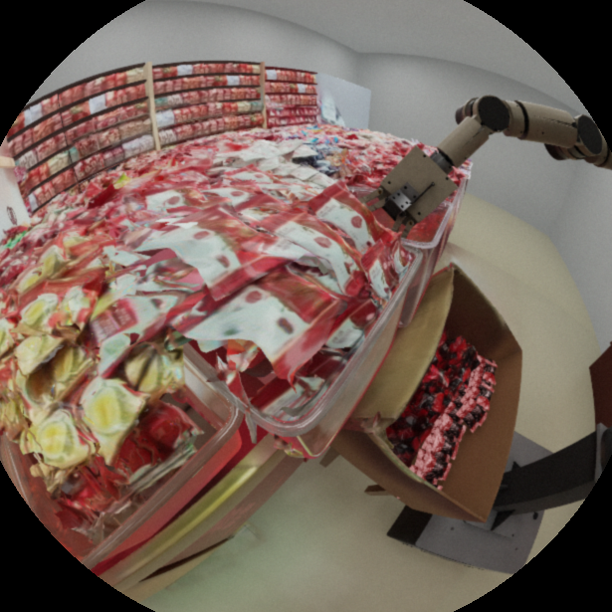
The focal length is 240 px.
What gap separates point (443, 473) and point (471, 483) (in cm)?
6.6

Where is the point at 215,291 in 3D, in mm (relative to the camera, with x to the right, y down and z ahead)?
(-42, -7, 103)

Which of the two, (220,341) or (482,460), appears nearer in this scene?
(220,341)

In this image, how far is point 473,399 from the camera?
1.323ft

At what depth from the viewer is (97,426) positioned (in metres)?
0.074

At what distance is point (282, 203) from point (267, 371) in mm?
126

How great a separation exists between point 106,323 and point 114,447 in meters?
0.072

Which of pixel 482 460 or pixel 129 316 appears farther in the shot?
pixel 482 460

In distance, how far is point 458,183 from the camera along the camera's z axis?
408 mm

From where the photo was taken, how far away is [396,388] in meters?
0.275

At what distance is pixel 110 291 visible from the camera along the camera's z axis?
12.2cm

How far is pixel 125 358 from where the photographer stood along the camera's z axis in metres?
0.102

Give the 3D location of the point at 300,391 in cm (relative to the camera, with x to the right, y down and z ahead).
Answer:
(-0.3, 4.2, 11.1)

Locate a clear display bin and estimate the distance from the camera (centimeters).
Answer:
[347,382], 10.8 centimeters

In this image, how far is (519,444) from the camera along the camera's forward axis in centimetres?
48.9

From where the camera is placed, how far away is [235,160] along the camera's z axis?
1.091ft

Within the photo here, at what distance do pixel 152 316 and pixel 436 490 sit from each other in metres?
0.333

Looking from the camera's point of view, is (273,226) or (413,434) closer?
(273,226)
